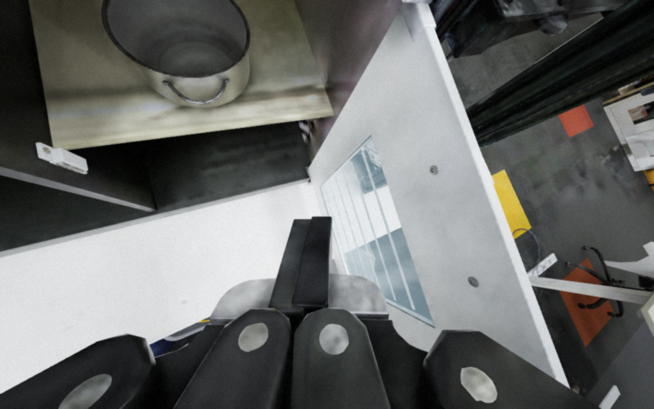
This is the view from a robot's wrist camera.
Between pixel (32, 13) and pixel (442, 68), which lies closer to the gripper fingers? Use a full sentence.
Of pixel (442, 68) and pixel (32, 13), the fingertips are closer to pixel (442, 68).
Could you work out the full three-part move from my fingertips to pixel (506, 249)? (in mm) Use a full sentence.
Measured from the fingertips in the gripper frame, pixel (506, 249) lies 103 mm right, 24 mm down and 28 mm forward.
